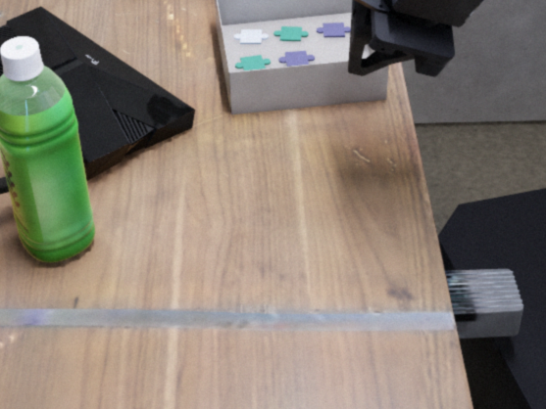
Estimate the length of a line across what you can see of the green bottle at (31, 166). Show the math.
True span ≈ 6.7 cm
Edge pixels: (4, 173), (82, 155)
Apparent span = √((82 - 4)² + (173 - 155)²) = 80 px
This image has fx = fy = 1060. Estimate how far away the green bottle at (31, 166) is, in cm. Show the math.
Distance from the camera = focal length × true span / apparent span = 1060 × 6.7 / 80 = 88.8 cm
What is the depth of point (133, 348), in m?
0.837
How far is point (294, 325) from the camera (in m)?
0.839
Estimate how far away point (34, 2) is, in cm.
123.9
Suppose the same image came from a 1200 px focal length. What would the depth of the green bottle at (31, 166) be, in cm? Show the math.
Distance from the camera = focal length × true span / apparent span = 1200 × 6.7 / 80 = 100.5 cm
